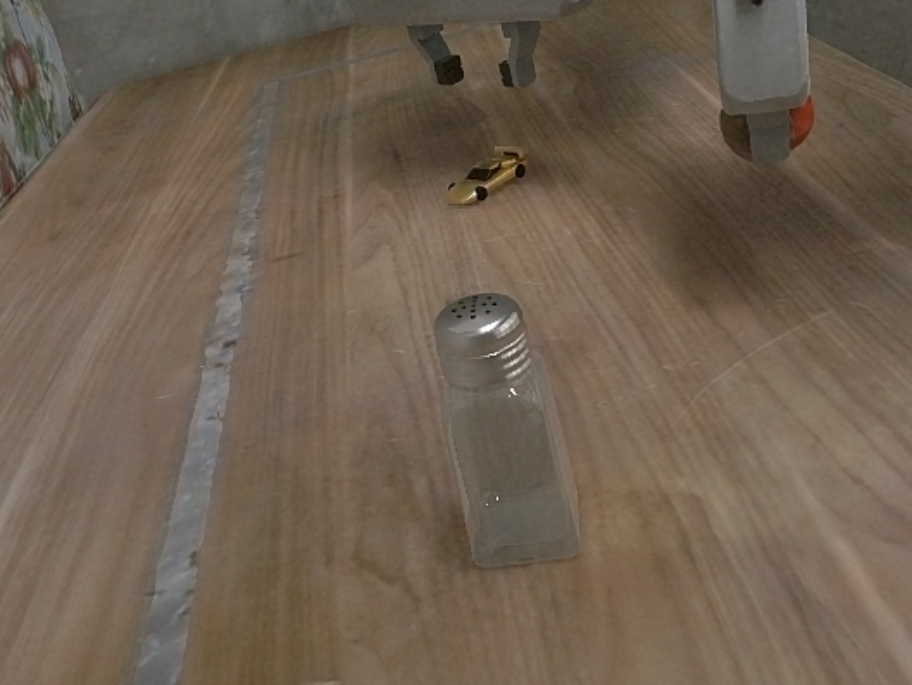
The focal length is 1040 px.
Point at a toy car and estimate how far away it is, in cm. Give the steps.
Position in the image: (476, 185)
Opposite edges: (447, 200), (527, 150)
Apparent size = sqrt((527 - 447)**2 + (200 - 150)**2) = 94 px
True size ~ 6.8 cm
Depth = focal length * true size / apparent size = 1040 * 6.8 / 94 = 75.2 cm
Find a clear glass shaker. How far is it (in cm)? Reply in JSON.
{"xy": [516, 465], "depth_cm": 36.4}
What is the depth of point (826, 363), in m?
0.449
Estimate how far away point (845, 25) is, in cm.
141.4
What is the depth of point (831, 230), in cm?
55.3
